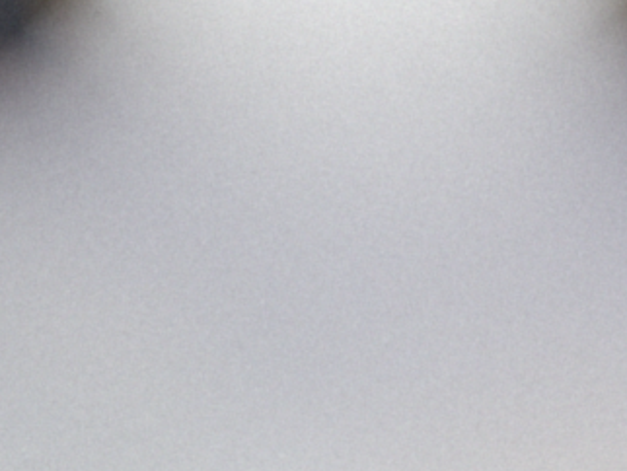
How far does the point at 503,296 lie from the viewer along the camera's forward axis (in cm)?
48.7

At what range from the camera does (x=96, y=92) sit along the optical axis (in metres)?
0.468

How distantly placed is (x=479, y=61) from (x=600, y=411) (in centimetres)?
19.4

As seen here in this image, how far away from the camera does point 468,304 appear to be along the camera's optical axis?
49.2 centimetres

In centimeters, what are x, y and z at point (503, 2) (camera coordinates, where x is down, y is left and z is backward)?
(-9.4, -7.7, -42.0)

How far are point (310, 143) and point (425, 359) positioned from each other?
0.126 meters

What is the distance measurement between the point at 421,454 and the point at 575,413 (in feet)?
0.276

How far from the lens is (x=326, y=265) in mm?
493

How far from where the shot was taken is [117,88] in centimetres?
46.5

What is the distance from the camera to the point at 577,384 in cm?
50.5

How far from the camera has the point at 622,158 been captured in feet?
1.456

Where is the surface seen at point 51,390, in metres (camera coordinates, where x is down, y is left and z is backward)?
(0.082, 0.137, -0.557)

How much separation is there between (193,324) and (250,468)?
0.096 m

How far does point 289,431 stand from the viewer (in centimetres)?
54.7

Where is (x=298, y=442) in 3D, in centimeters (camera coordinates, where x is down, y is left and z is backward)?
(11.0, 0.8, -55.0)

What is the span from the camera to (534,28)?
1.387 ft
